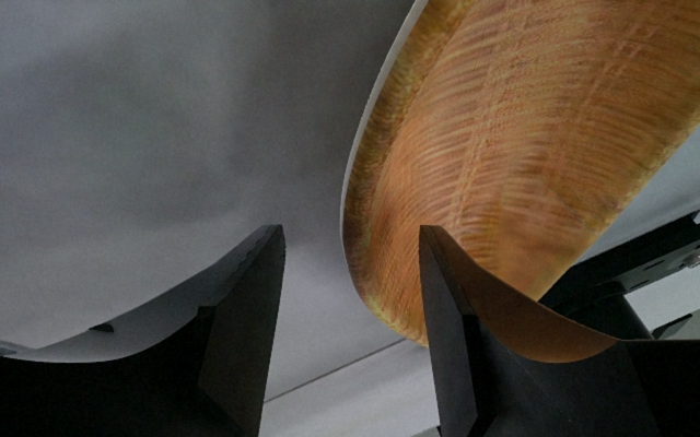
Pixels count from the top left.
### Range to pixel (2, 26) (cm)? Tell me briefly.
The estimated depth of pixel (2, 26) from the camera is 9 cm.

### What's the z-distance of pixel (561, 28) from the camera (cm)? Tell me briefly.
Relative to the camera, pixel (561, 28) sits at a depth of 13 cm.

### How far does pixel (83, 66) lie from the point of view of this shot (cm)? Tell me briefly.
Seen from the camera, pixel (83, 66) lies at a depth of 10 cm.

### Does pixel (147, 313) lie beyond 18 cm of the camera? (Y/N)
N

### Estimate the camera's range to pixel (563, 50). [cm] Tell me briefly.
The estimated depth of pixel (563, 50) from the camera is 14 cm.

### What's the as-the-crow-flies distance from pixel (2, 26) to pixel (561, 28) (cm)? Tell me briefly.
Going straight from pixel (2, 26) to pixel (561, 28) covers 13 cm.

